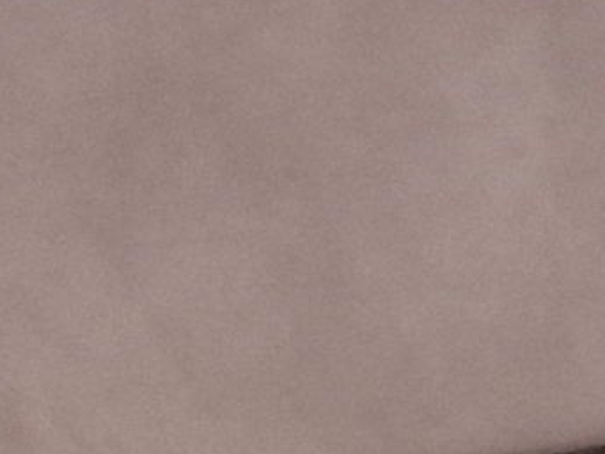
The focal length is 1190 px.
- estimated 3D distance, point (x=570, y=217) to point (x=36, y=89) (millimeters): 95
- point (x=570, y=217) depth estimate (millimeters): 212
- 3D distance between point (x=568, y=219) and point (x=314, y=148) (millimeters): 48
